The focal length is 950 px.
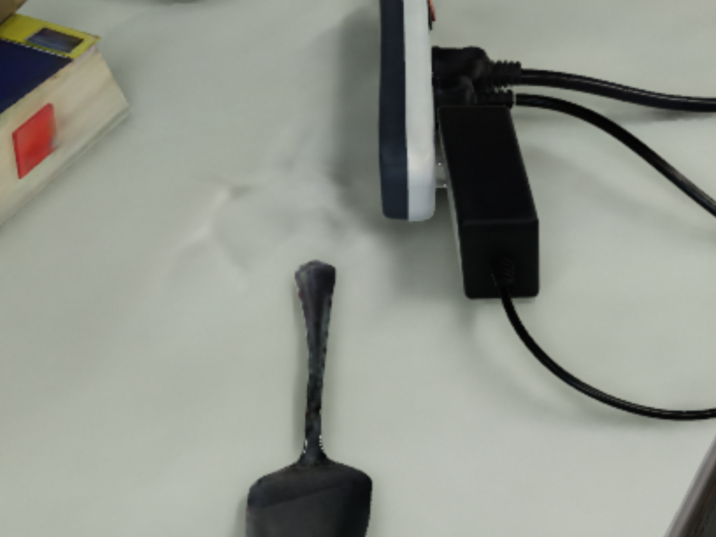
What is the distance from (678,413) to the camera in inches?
15.83

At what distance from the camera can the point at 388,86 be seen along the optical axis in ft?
1.737

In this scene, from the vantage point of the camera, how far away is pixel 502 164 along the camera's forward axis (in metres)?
0.470

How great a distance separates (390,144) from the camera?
1.615ft

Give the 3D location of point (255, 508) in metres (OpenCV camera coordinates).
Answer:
(-0.037, 0.094, 0.385)

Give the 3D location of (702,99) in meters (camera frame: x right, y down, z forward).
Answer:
(0.213, -0.108, 0.575)

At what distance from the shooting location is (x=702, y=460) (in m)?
0.388

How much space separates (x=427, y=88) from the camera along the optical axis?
52.9 cm

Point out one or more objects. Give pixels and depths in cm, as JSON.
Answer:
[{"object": "power strip", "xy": [402, 53], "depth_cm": 55.1}]

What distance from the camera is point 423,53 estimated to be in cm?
55.3

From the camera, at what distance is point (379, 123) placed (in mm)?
507
